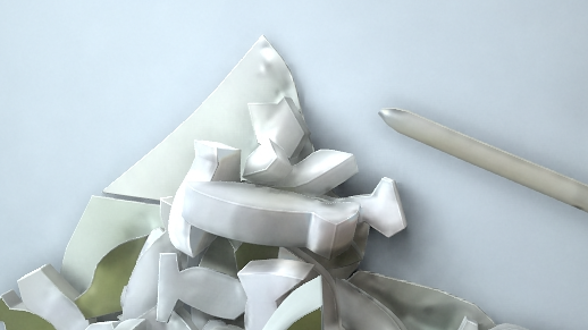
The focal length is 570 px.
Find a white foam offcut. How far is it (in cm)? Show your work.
Location: (304, 220)
Edge pixels: (182, 202), (353, 233)
Size in pixels = √((353 − 182)² + (233 − 202)²) = 174 px
Physical size ≈ 5.9 cm
Distance from the camera = focal length × physical size ÷ size in pixels = 570 × 5.9 ÷ 174 = 19.3 cm
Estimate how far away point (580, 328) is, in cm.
20.5
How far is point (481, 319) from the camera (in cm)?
21.0
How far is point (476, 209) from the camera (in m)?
0.21
